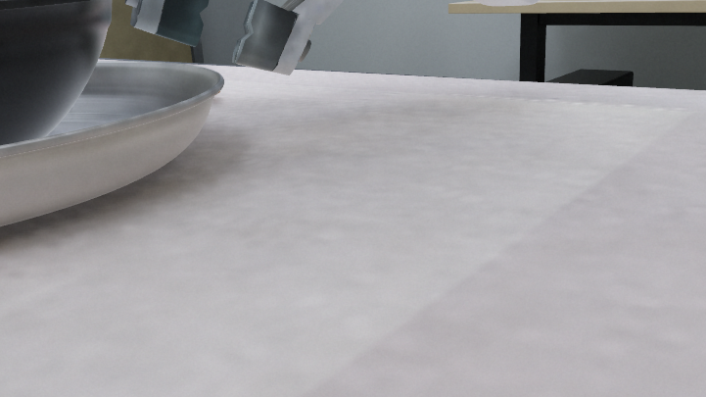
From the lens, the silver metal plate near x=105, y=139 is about 14.7 cm away.
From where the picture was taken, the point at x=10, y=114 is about 16.2 cm away.
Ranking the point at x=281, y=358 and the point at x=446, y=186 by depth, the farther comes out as the point at x=446, y=186.
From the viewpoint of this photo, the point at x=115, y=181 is 15.8 cm away.
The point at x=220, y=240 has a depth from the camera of 13.6 cm.
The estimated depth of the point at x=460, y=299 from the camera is 10.5 cm.
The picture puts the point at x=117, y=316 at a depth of 10.7 cm.
